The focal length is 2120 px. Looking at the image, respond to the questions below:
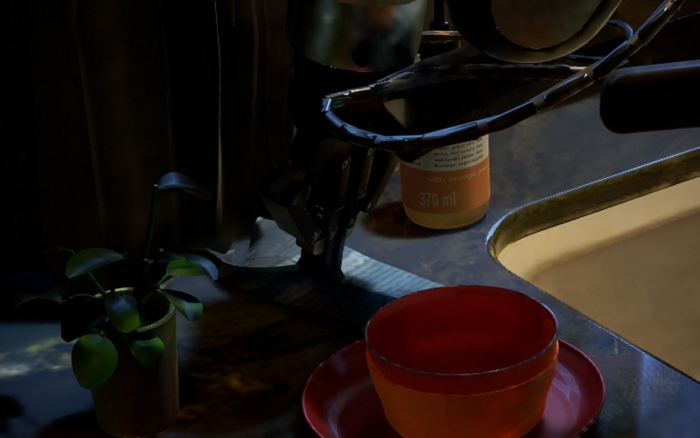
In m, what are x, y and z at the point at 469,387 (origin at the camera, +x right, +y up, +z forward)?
(0.071, -0.100, 1.255)

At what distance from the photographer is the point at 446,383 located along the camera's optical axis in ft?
4.116

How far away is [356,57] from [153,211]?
158mm

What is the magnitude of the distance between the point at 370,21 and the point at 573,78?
0.181m

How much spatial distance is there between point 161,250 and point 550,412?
10.41 inches

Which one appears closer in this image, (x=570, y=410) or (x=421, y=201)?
(x=570, y=410)

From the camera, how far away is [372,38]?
4.331 feet

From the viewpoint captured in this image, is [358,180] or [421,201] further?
[421,201]

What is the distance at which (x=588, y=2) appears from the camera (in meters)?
1.223

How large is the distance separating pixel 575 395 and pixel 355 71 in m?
0.247

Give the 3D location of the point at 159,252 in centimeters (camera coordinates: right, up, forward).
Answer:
(-11.5, -2.0, 128.2)

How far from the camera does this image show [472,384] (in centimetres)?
125.4

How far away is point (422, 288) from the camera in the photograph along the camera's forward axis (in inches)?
58.55

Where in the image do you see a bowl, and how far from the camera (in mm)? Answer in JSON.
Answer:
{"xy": [474, 338], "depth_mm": 1364}

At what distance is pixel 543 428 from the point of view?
1310 millimetres

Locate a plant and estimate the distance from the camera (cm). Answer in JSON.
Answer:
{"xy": [119, 339], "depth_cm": 129.9}

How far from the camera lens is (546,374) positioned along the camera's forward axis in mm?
1280

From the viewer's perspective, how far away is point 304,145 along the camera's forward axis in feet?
4.512

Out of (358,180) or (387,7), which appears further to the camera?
(358,180)
